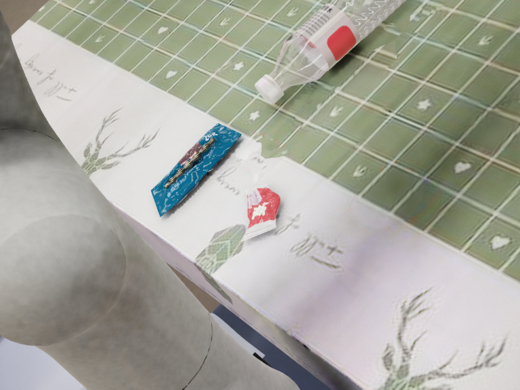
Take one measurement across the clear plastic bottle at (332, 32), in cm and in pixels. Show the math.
True span: about 5.8 cm
Endpoints: (315, 13), (349, 51)
Apparent span = sqrt((349 - 315)^2 + (51 - 13)^2) = 51 px
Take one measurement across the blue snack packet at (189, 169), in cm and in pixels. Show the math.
True span: about 12.4 cm
Endpoints: (156, 205), (230, 128)
Apparent span = sqrt((230 - 156)^2 + (205 - 128)^2) = 107 px
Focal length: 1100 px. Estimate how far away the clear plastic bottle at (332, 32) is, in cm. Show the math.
Distance from the camera = focal length * true span / apparent span = 1100 * 5.8 / 51 = 125.1 cm
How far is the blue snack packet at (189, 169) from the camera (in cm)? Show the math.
Distance from the camera = focal length * true span / apparent span = 1100 * 12.4 / 107 = 127.5 cm
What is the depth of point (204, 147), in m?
1.242
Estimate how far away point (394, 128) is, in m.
1.146
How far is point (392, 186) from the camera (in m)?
1.091
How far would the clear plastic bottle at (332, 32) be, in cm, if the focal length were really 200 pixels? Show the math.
Distance from the camera = focal length * true span / apparent span = 200 * 5.8 / 51 = 22.7 cm
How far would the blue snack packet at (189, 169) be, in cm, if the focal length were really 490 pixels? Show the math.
Distance from the camera = focal length * true span / apparent span = 490 * 12.4 / 107 = 56.8 cm
